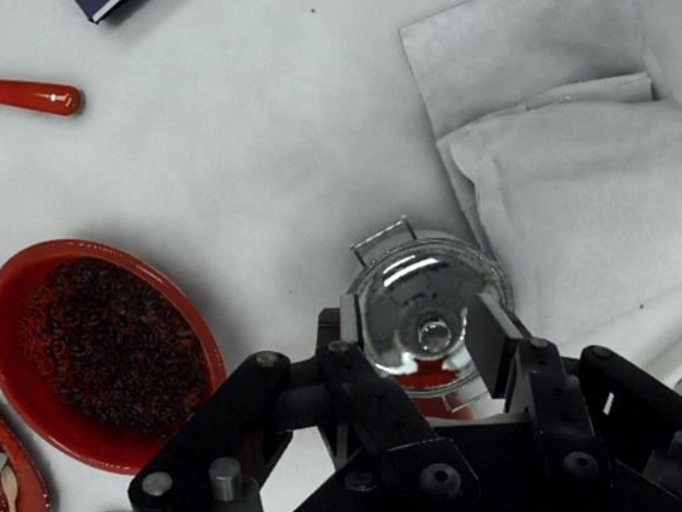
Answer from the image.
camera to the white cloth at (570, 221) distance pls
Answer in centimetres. ~25.4 centimeters
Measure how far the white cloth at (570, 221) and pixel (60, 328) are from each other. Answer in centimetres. ~31.2 centimeters
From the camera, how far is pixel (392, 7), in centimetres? ~23.6 centimeters
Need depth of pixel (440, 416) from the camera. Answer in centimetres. ~28.5 centimeters
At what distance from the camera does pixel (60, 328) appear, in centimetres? ~25.8 centimeters
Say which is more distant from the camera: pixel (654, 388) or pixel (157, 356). pixel (157, 356)
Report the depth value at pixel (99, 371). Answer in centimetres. ~28.2 centimeters
